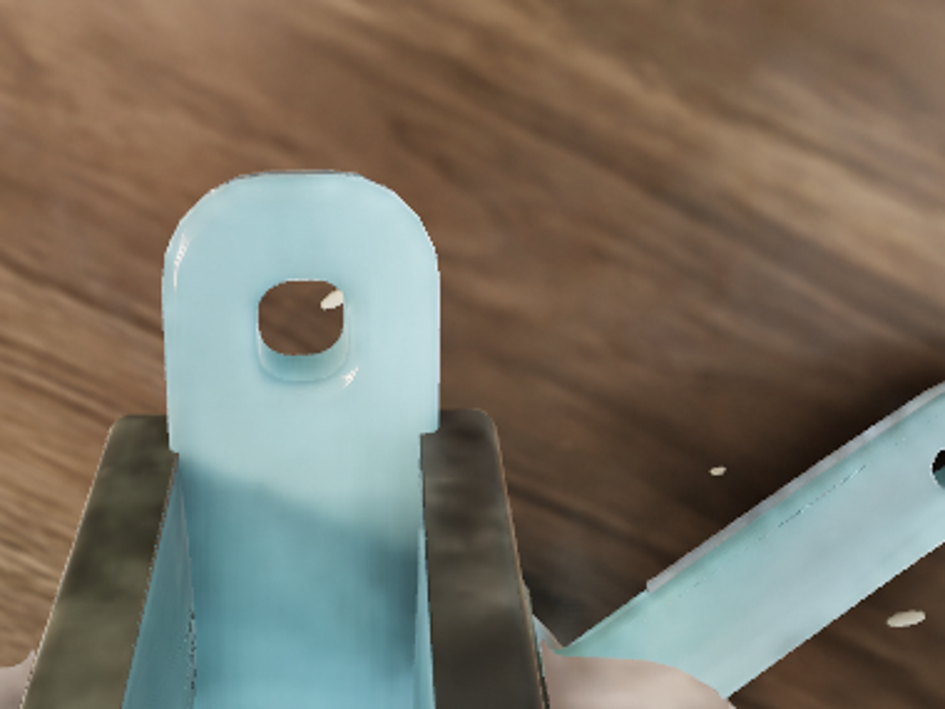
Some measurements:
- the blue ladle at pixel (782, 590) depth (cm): 16
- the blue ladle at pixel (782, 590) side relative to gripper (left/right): right
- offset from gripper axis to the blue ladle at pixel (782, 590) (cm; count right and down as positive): 7, 5
